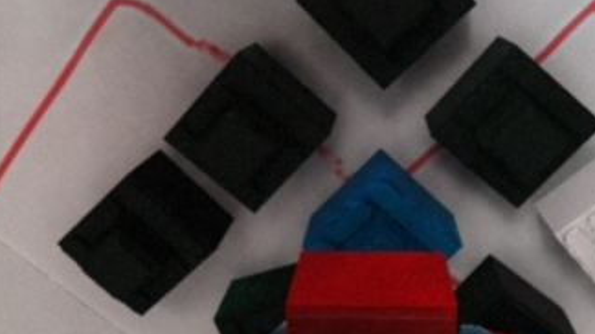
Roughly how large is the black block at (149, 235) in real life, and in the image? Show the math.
Real size ≈ 3.1 cm
Endpoints: (108, 194), (188, 275)
Size in pixels = √((188 − 108)² + (275 − 194)²) = 114 px
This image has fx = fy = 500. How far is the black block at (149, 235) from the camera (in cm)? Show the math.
Depth = focal length × real size ÷ size in pixels = 500 × 3.1 ÷ 114 = 13.6 cm
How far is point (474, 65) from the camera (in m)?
0.144
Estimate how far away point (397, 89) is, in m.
0.150
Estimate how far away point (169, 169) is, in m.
0.151
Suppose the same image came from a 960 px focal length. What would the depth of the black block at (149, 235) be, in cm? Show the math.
Depth = focal length × real size ÷ size in pixels = 960 × 3.1 ÷ 114 = 26.1 cm
